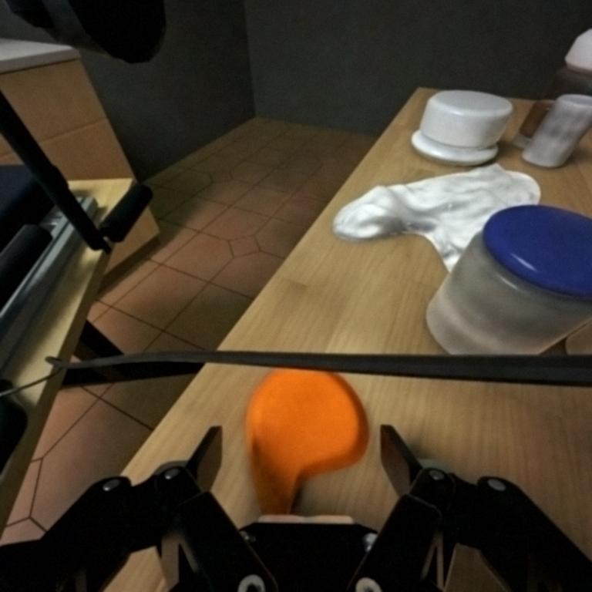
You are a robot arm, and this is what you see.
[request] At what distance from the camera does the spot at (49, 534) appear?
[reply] approximately 7.2 centimetres
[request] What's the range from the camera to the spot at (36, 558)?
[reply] approximately 6.6 centimetres
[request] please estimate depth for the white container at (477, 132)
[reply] approximately 38.9 centimetres
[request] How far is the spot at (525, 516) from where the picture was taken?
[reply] approximately 7.9 centimetres
